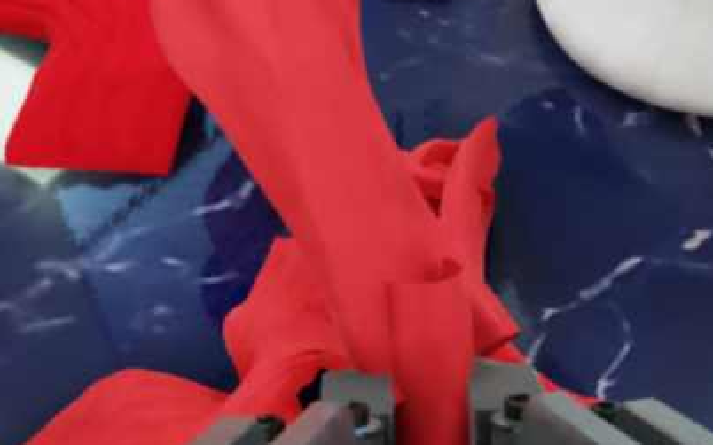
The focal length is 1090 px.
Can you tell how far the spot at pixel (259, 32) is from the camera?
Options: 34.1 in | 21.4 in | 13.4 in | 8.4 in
8.4 in

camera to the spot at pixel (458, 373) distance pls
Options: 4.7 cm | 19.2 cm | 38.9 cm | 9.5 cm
19.2 cm

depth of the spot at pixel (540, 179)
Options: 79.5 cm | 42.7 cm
42.7 cm

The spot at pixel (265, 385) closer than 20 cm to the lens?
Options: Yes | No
No

